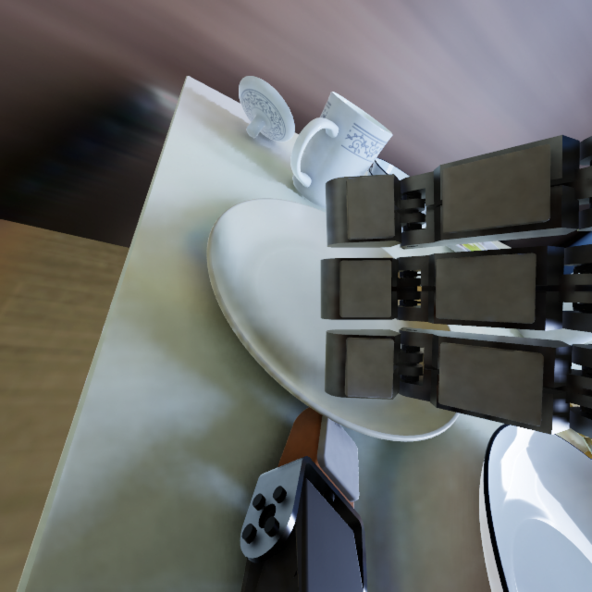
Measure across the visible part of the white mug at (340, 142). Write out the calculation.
Physical size ≈ 12.7 cm
Edges: (301, 194), (364, 111)
Size in pixels = √((364 − 301)² + (194 − 111)²) = 104 px
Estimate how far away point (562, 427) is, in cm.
9.7
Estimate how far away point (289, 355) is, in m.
0.146
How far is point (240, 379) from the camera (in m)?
0.130
